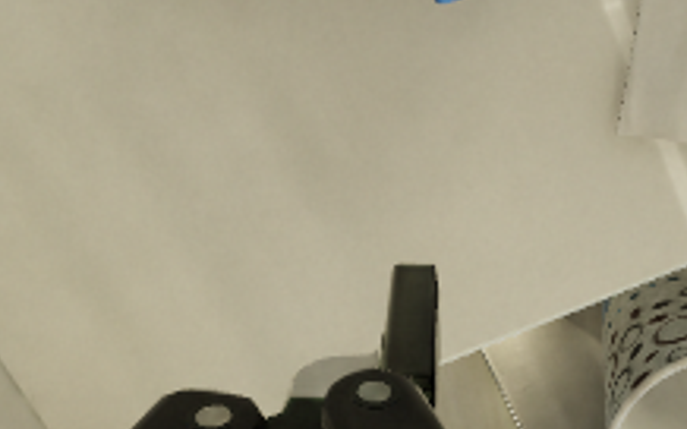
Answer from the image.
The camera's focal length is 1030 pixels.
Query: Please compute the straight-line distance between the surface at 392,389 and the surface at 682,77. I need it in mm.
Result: Roughly 156 millimeters in a straight line.
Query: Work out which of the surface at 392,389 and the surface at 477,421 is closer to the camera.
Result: the surface at 392,389
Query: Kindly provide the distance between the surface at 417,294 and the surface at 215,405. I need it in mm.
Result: They're about 42 millimeters apart.
